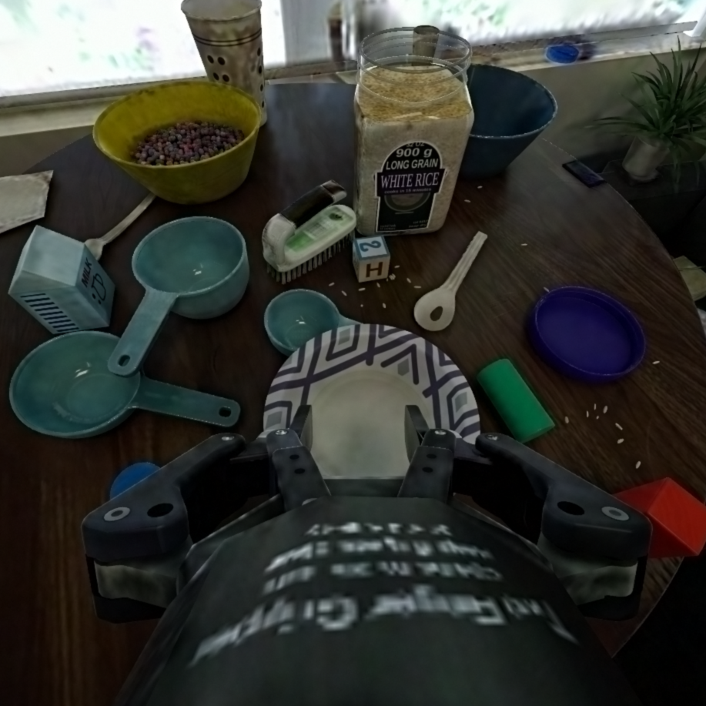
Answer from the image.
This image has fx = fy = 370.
| depth of the off-white spoon at (x=458, y=272) | 14.7 inches |
| the green cylinder at (x=512, y=408) observed depth | 10.8 inches |
| nearest pick (the teal measuring cup at (x=184, y=259), the green potted plant at (x=647, y=155)) | the teal measuring cup |
| distance camera to the spot at pixel (x=31, y=327) | 13.2 inches |
| d(the green cylinder at (x=512, y=408), the teal measuring cup at (x=184, y=259)) | 12.5 inches |
| viewer distance to the spot at pixel (x=492, y=453) | 5.1 inches |
| the clear jar at (x=404, y=139) range from camera | 12.2 inches |
| nearer the camera, the yellow bowl at (x=207, y=182) or the spot at pixel (x=81, y=577) | the spot at pixel (x=81, y=577) |
